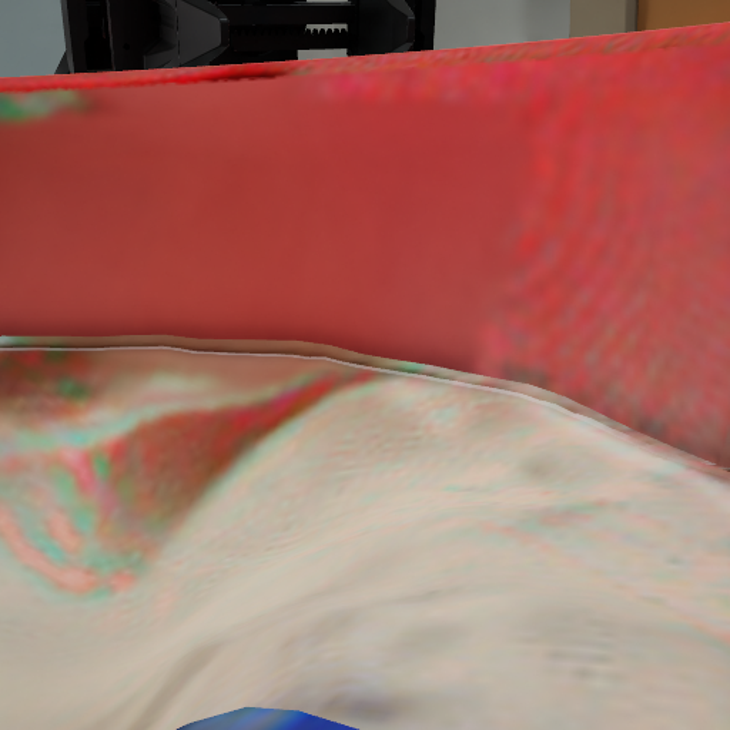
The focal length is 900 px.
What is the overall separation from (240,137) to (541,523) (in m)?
0.126

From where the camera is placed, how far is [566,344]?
0.180 m

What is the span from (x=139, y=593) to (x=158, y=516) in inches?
0.76

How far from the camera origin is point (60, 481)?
0.197 metres

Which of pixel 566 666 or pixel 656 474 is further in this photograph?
pixel 656 474

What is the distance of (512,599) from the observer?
109 mm

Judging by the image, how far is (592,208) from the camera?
17.5 cm

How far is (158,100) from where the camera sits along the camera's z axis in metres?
0.219

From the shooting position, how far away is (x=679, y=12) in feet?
5.160

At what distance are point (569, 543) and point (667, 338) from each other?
53 mm

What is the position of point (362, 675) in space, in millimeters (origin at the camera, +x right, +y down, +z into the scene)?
(0, 33, 94)

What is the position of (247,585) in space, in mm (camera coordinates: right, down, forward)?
(-21, 39, 158)

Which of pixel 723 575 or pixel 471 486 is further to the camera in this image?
pixel 471 486

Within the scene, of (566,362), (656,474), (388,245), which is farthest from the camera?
(388,245)

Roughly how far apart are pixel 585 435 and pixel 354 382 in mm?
57

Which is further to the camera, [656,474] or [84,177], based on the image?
[84,177]

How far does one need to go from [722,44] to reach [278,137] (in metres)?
0.101

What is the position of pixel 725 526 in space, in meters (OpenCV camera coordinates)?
(0.051, 0.023, 0.126)

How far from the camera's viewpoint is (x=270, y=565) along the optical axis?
164 mm

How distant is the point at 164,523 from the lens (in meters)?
0.188

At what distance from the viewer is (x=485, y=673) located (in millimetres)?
92

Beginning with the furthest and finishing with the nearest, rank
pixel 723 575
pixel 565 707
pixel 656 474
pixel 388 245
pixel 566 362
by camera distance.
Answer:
pixel 388 245 → pixel 566 362 → pixel 656 474 → pixel 723 575 → pixel 565 707

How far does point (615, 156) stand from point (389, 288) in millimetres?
60
